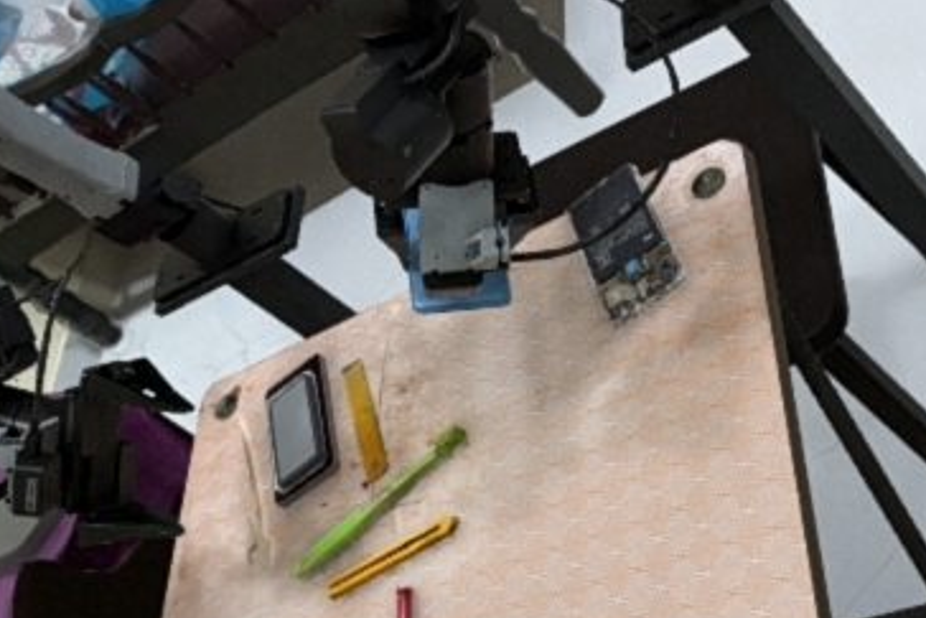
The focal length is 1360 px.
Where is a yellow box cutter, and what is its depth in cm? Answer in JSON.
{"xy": [403, 550], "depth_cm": 106.2}
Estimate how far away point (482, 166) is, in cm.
95.4
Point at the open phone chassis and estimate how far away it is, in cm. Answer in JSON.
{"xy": [642, 275], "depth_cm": 105.4}
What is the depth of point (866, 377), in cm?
132.1
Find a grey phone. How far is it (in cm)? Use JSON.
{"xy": [304, 415], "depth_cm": 121.2}
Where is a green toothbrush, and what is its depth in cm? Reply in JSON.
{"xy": [441, 448], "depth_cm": 109.2}
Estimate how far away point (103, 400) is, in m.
1.09
